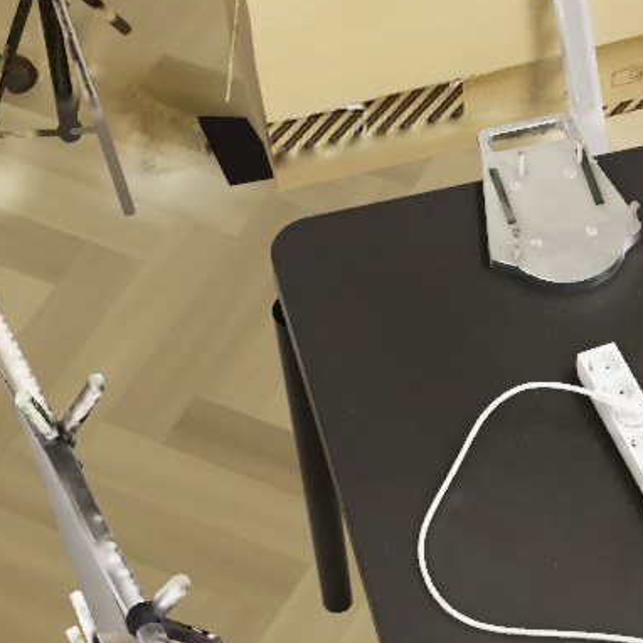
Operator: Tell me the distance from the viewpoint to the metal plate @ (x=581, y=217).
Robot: Estimated at 4.40 m.
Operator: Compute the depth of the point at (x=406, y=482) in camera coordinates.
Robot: The depth is 4.18 m.
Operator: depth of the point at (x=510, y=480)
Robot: The depth is 4.17 m.
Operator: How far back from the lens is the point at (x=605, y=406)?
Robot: It's about 4.18 m away.
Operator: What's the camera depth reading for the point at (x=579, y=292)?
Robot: The camera is 4.35 m from the point at (x=579, y=292).
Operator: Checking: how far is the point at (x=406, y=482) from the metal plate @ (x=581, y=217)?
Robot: That's roughly 0.44 m.
